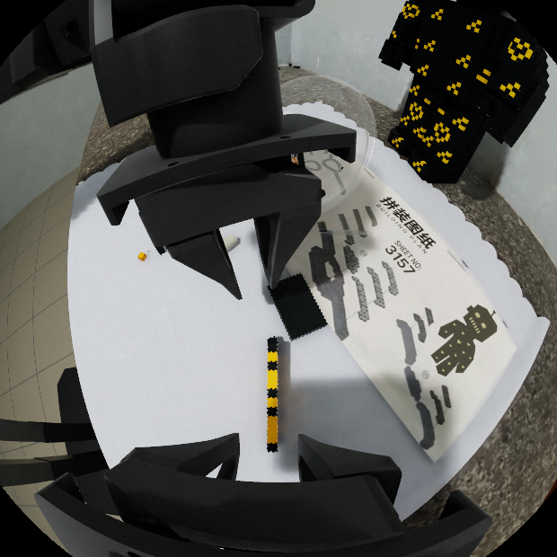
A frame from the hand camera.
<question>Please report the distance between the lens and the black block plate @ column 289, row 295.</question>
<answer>roughly 7.8 inches</answer>
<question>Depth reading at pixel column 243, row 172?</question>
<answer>roughly 3.0 inches</answer>
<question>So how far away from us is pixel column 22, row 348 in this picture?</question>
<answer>roughly 35.1 inches</answer>
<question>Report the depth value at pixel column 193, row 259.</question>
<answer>roughly 3.7 inches</answer>
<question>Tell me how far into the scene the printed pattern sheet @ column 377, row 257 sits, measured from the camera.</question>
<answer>roughly 8.7 inches</answer>
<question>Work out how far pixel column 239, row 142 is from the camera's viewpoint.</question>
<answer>roughly 2.8 inches</answer>
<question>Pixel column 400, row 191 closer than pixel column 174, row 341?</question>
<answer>no</answer>
